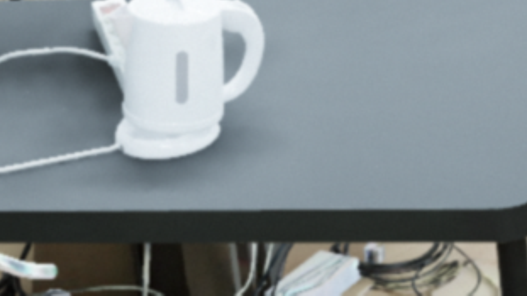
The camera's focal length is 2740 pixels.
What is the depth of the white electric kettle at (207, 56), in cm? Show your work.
Physical size: about 18.5 cm
Edges: (123, 69), (262, 49)
Size in pixels = sqrt((262 - 123)^2 + (69 - 49)^2) = 140 px
Depth = focal length * physical size / size in pixels = 2740 * 18.5 / 140 = 362.1 cm
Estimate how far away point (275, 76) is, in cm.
375.0
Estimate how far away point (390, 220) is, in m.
3.342
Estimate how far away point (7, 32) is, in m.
4.028
